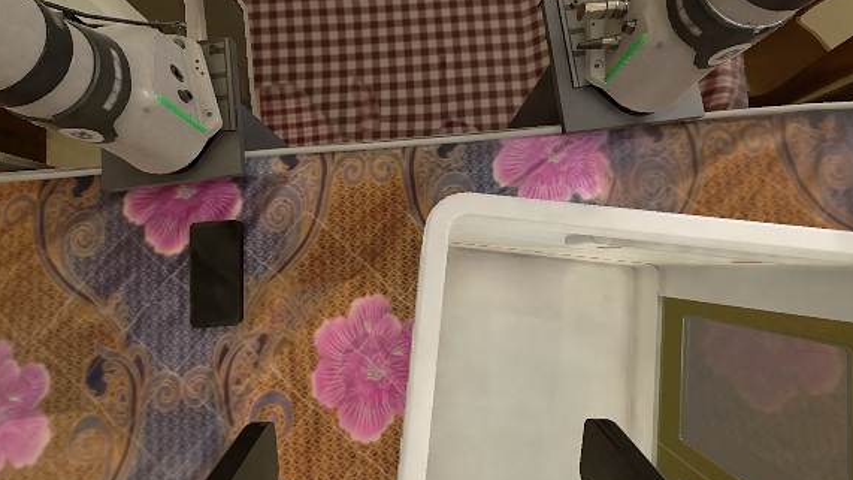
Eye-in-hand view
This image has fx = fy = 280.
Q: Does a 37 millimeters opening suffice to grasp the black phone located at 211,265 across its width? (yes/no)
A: No.
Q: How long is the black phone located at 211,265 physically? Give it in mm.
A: 170
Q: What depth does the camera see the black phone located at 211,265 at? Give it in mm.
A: 450
